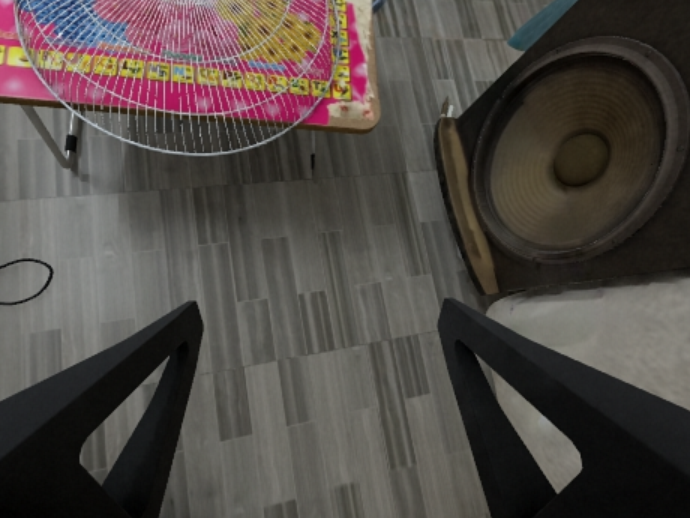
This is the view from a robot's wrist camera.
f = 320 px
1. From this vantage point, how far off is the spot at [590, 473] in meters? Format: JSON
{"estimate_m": 0.061}
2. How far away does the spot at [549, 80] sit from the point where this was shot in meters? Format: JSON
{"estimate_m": 0.608}
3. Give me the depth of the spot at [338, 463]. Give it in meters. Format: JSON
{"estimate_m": 0.641}
